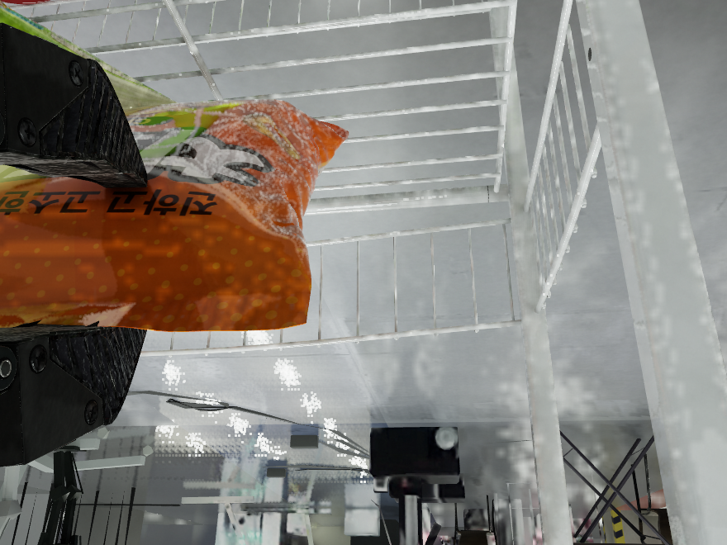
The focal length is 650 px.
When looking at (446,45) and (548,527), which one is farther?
(548,527)

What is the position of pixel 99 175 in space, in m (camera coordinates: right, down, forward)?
(-0.074, -0.027, 0.179)

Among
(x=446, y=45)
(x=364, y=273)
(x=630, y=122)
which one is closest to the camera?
(x=630, y=122)

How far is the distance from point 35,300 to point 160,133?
0.289 feet

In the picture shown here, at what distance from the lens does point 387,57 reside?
119.8cm

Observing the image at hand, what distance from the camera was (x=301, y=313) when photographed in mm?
154

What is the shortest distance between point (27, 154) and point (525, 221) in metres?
0.364

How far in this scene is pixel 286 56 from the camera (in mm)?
1197

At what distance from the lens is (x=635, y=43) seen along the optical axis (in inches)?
7.36

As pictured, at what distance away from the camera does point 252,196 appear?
0.194 metres

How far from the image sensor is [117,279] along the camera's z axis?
0.563 feet

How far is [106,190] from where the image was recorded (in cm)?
19.2

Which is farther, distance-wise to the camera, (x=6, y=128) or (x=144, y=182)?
(x=144, y=182)

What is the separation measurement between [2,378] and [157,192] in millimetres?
85

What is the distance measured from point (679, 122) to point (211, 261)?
4.670 feet

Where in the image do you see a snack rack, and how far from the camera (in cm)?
(686,342), 15.1 cm

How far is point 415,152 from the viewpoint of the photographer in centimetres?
146.9

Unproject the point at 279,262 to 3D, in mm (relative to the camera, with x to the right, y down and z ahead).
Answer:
(-22, -3, 167)
